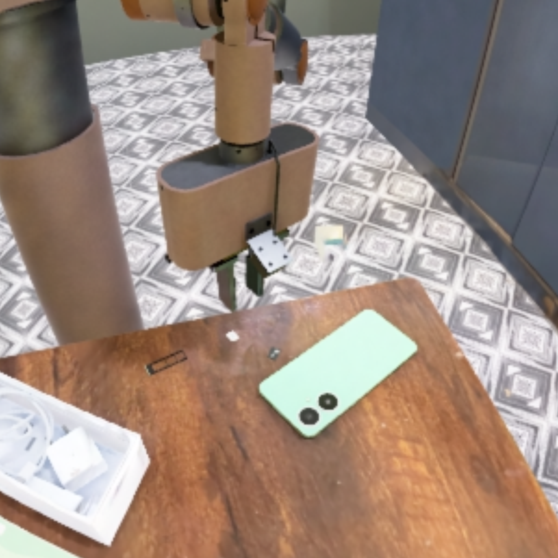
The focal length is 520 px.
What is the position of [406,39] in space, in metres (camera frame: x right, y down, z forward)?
(0.485, -0.931, 1.830)

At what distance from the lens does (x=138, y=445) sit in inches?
16.45

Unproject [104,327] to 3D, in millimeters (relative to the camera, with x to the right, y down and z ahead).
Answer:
(-301, 82, 863)

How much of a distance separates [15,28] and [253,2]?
14.08 inches

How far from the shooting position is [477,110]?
1.568m

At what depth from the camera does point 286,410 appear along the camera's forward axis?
0.489 meters

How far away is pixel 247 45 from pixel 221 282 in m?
0.237

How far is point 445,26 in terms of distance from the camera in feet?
5.218

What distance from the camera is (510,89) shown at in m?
1.393

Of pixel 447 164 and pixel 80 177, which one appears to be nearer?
pixel 80 177

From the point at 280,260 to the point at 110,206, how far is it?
0.421 meters

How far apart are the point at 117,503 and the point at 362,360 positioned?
28.2 cm

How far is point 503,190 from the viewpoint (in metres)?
1.548

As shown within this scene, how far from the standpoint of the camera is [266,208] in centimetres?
43.7

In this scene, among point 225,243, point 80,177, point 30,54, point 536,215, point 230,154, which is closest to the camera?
point 230,154

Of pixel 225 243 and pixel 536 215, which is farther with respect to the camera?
pixel 536 215

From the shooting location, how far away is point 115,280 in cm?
83.1

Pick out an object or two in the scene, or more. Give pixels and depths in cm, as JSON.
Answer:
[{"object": "white charger plug", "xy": [78, 451], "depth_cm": 41.9}, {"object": "mint green smartphone", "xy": [317, 371], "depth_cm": 52.2}, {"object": "white charging cable", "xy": [34, 466], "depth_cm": 40.6}]
